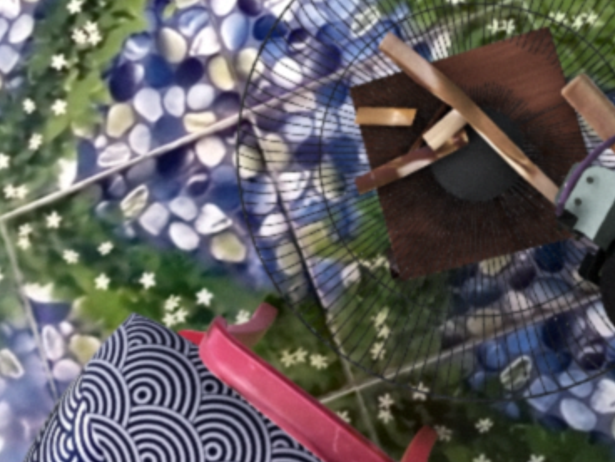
(1) What is the distance between the camera and the split firewood strip near [455, 94]? Measure in inches.
Solution: 37.8
(2) Identify the one closer to the camera: point [62, 102] or the black wire basket near [470, 163].
Solution: black wire basket near [470, 163]
(3) Distance from camera to point [151, 72]: does it exceed 20 inches?
Solution: Yep
(4) So how far away from us is the wooden offcut near [600, 116] in this picture? Measure in inches.
Solution: 36.6
(5) How much farther off is point [2, 102] than point [565, 146]? Measure in inches.
Solution: 14.9
